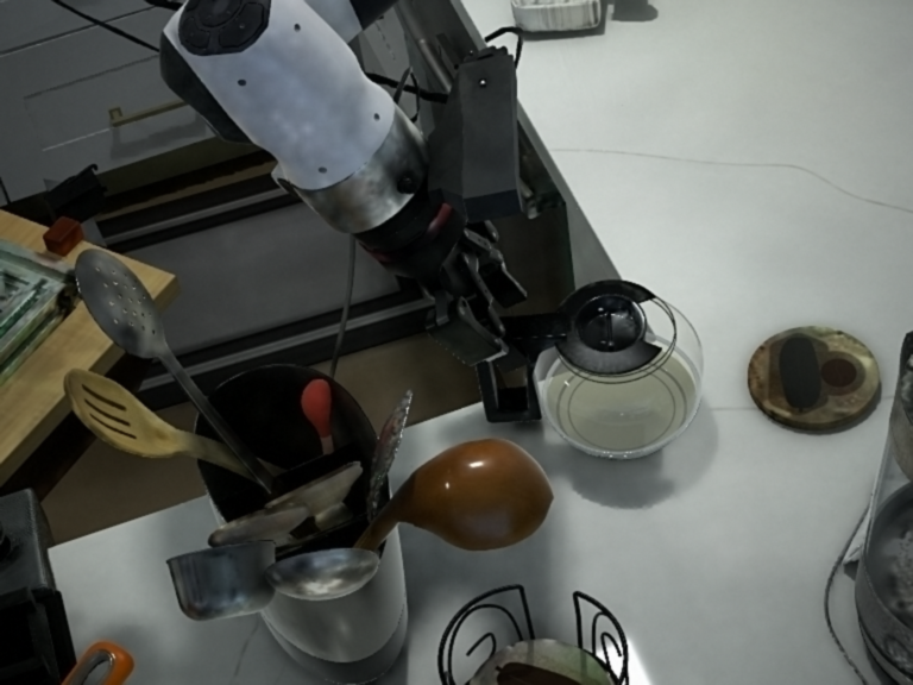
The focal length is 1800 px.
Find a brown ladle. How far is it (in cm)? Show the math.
Position in the image: (497, 506)
Endpoints: (452, 446), (453, 545)
Span in pixels = √((453 − 452)² + (545 − 446)²) = 99 px
Real span ≈ 6.2 cm
Depth = focal length × real span ÷ span in pixels = 1800 × 6.2 ÷ 99 = 112.7 cm
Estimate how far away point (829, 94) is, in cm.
160.8
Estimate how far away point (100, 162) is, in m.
2.85
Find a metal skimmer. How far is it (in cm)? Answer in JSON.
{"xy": [102, 316], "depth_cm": 115.6}
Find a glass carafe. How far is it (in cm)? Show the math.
Position in the image: (644, 388)
Endpoints: (569, 443), (621, 279)
Span in pixels = √((621 − 569)² + (443 − 279)²) = 172 px
Real span ≈ 12.9 cm
Depth = focal length × real span ÷ span in pixels = 1800 × 12.9 ÷ 172 = 135.0 cm
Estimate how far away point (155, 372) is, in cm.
272.9
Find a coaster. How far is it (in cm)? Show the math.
Position in the image: (829, 371)
Endpoints: (748, 378), (879, 378)
Span in pixels = 879 − 748 = 131 px
Real span ≈ 9.9 cm
Depth = focal length × real span ÷ span in pixels = 1800 × 9.9 ÷ 131 = 136.0 cm
